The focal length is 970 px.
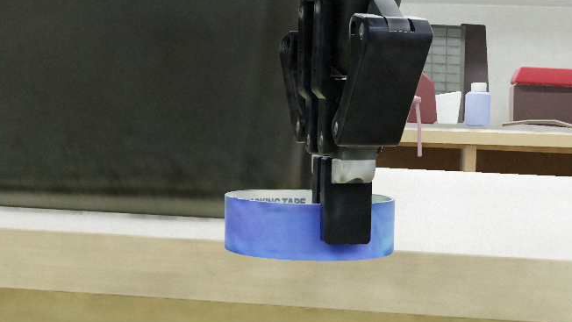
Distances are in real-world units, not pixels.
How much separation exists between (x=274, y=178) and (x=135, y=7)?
0.144 metres

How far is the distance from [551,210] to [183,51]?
1.169 feet

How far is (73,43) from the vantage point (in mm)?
648

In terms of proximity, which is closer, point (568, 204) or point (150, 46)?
point (150, 46)

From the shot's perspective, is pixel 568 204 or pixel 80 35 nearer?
pixel 80 35

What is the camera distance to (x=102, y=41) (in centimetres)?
64.5

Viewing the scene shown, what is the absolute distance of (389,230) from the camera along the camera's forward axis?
1.496 feet

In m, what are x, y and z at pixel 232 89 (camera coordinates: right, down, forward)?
(-0.034, -0.047, 0.633)

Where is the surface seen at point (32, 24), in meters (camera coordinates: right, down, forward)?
(-0.168, -0.091, 0.651)

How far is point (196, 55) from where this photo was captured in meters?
0.636

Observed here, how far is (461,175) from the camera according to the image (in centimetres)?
123.4

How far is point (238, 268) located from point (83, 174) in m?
0.156

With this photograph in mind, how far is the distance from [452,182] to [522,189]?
102 millimetres

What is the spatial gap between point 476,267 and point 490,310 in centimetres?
2.5

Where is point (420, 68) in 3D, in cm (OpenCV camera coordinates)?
(5.3, -3.6, 38.2)

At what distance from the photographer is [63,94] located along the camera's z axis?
651 millimetres

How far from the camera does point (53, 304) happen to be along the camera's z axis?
827mm

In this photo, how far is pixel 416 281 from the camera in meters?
0.536

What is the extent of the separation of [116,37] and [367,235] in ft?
0.931

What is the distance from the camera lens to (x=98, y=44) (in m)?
0.645
